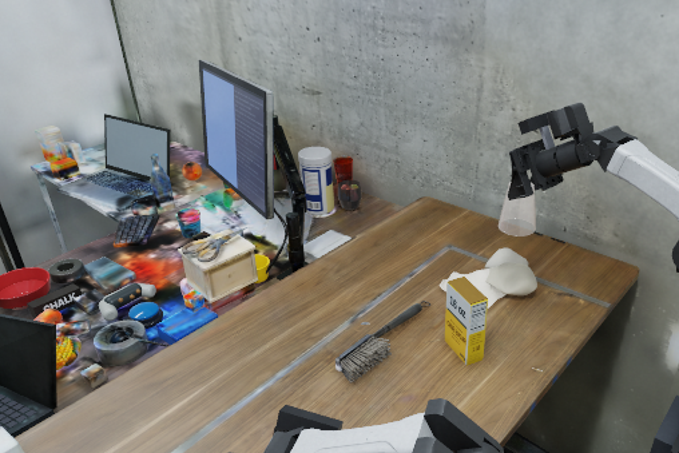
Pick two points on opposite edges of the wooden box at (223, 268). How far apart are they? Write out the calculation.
Physical size ≈ 18.5 cm
Endpoints: (185, 277), (255, 261)
Size in the image = sqrt((255 - 185)^2 + (277 - 261)^2) = 72 px
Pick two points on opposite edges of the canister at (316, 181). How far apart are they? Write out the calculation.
Physical size ≈ 22.9 cm
Endpoints: (314, 147), (318, 214)
Size in the image = sqrt((318 - 314)^2 + (214 - 147)^2) = 67 px
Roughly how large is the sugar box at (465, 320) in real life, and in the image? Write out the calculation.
Physical size ≈ 18.4 cm
Endpoints: (464, 363), (467, 280)
Size in the image = sqrt((467 - 464)^2 + (363 - 280)^2) = 83 px
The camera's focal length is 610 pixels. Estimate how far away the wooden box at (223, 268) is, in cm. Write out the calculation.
Depth = focal length * physical size / size in the image = 610 * 18.5 / 72 = 156.7 cm
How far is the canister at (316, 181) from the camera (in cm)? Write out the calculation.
Depth = focal length * physical size / size in the image = 610 * 22.9 / 67 = 208.5 cm
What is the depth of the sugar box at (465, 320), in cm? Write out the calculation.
Depth = focal length * physical size / size in the image = 610 * 18.4 / 83 = 135.2 cm
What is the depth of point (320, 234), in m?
1.973
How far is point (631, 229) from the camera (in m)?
1.642
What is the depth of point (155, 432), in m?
1.162
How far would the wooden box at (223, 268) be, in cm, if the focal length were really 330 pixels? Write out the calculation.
Depth = focal length * physical size / size in the image = 330 * 18.5 / 72 = 84.8 cm
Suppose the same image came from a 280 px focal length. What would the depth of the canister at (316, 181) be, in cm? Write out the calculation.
Depth = focal length * physical size / size in the image = 280 * 22.9 / 67 = 95.7 cm
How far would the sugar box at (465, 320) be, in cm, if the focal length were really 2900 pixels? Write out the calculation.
Depth = focal length * physical size / size in the image = 2900 * 18.4 / 83 = 642.9 cm
